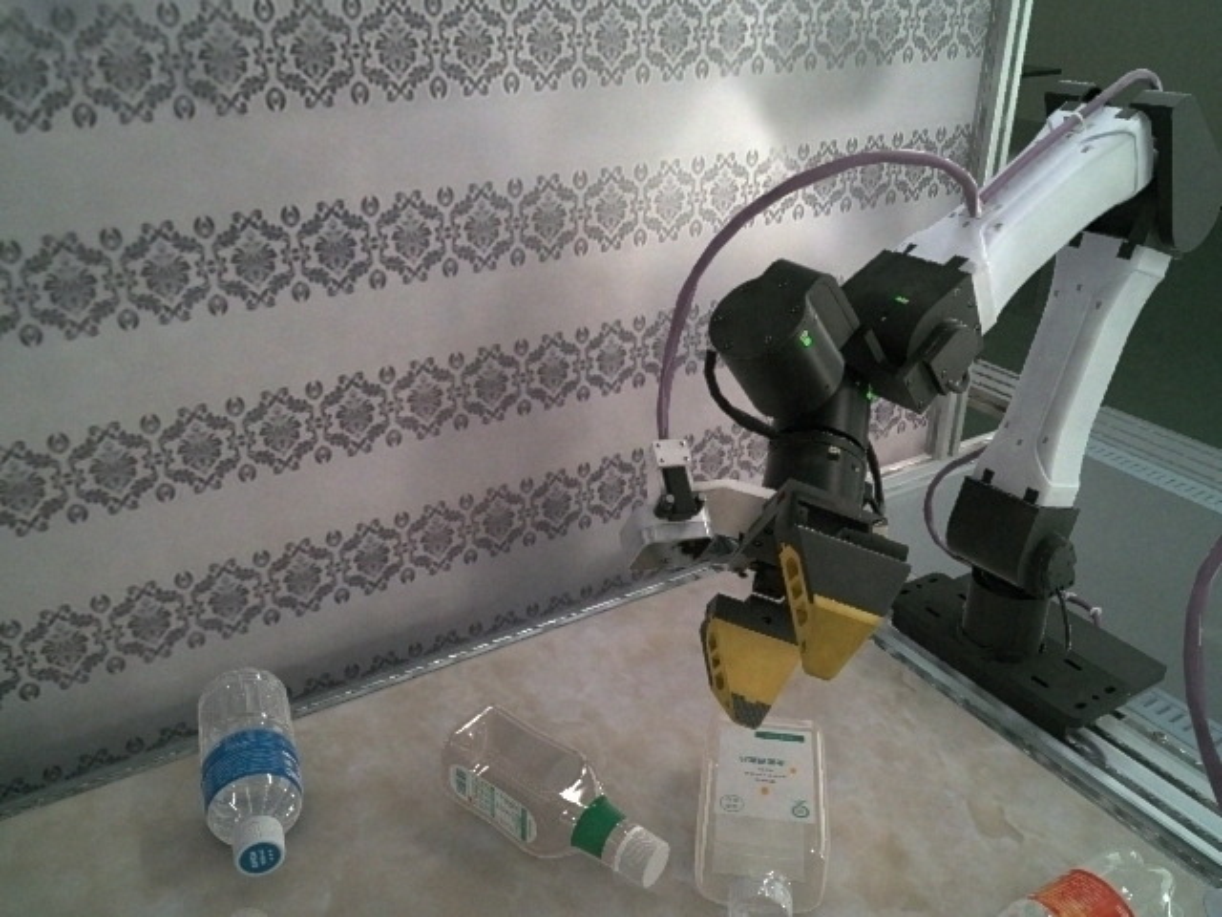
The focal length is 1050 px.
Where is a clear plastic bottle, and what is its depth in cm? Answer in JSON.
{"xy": [231, 709], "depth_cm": 72.6}
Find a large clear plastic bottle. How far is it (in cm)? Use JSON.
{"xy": [745, 818], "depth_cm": 65.1}
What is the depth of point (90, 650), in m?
0.791
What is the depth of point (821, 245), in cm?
102.8
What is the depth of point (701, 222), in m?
0.941
